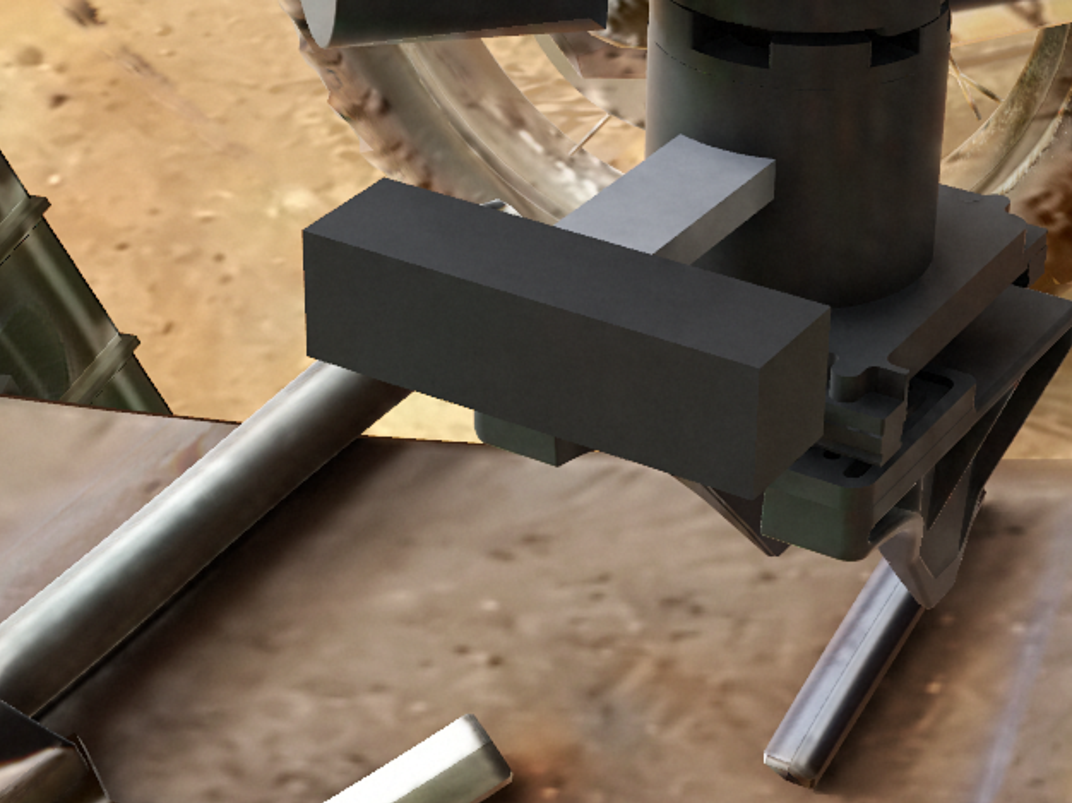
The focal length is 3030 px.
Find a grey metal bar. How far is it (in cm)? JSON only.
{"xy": [848, 678], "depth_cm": 69.1}
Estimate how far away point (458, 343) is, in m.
0.517
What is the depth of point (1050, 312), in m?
0.621
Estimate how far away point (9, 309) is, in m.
0.996
